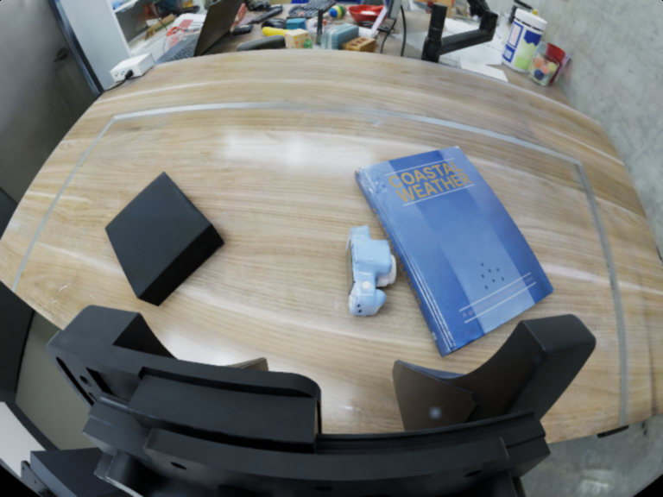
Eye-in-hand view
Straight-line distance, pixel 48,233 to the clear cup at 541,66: 1.367 m.
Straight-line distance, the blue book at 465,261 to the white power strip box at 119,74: 1.010 m.
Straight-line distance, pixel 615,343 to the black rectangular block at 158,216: 0.661 m.
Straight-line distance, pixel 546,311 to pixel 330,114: 0.438 m.
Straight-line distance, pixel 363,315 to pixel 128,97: 0.786 m.
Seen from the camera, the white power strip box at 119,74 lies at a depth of 0.585 m.
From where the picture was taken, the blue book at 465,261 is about 0.289 m away.
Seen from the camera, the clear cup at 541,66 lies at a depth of 0.608 m.
